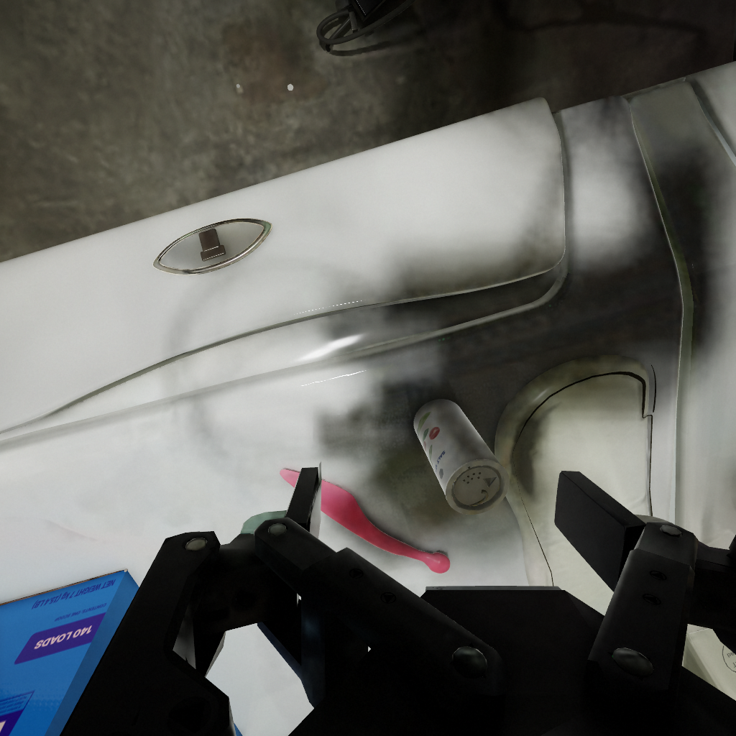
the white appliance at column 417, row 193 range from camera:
333 mm.
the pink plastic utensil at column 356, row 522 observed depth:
373 mm.
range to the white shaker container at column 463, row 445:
282 mm.
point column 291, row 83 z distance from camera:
1015 mm.
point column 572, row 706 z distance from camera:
66 mm.
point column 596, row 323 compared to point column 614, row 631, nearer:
Point column 614, row 631.
